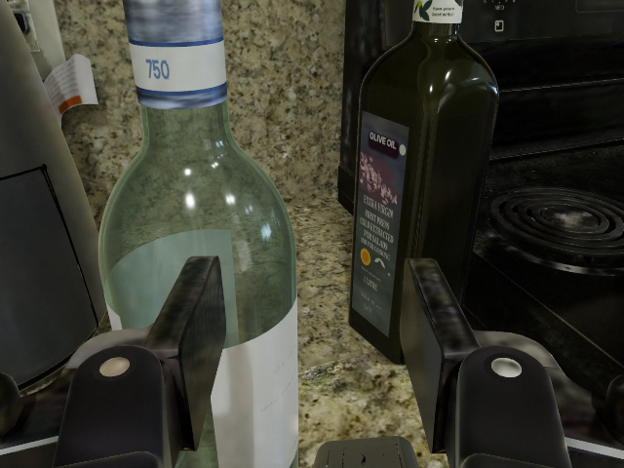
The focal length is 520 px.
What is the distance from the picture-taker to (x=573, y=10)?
1.934 feet

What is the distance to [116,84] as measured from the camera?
54.1cm

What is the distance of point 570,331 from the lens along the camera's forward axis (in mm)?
366

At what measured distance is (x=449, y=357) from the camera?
80 mm

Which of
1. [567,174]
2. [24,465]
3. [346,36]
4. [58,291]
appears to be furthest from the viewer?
[567,174]

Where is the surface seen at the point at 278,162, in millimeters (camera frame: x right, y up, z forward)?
(-42, 90, 650)

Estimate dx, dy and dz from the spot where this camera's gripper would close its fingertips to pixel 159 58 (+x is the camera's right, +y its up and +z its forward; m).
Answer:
(-0.046, 0.066, 0.035)

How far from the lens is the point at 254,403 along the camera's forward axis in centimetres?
20.1

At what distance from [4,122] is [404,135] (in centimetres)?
24.8

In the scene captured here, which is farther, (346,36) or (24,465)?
(346,36)

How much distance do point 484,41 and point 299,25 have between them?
0.20 metres

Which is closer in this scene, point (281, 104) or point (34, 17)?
point (34, 17)

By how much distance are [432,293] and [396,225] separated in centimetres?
26.8

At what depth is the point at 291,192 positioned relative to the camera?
0.68 m

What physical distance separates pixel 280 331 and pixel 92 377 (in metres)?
0.13

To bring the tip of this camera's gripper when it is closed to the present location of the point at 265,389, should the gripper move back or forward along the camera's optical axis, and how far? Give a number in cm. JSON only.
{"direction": "forward", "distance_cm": 8.2}

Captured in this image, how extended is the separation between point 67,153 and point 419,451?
0.35 meters

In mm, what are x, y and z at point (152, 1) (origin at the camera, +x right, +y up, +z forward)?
(-46, 66, 148)

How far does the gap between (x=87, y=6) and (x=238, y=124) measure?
0.633ft

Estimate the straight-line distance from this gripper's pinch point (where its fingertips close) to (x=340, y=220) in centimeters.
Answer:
52.0

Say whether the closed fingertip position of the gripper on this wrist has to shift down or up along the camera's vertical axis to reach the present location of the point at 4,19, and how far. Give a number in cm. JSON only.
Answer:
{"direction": "up", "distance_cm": 15.6}

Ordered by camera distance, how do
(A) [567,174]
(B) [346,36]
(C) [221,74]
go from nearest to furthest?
1. (C) [221,74]
2. (B) [346,36]
3. (A) [567,174]

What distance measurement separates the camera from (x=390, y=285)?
1.264 feet

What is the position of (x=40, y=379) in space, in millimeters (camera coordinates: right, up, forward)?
(-203, -109, 387)

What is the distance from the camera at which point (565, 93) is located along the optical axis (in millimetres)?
662

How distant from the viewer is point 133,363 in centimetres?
7.2
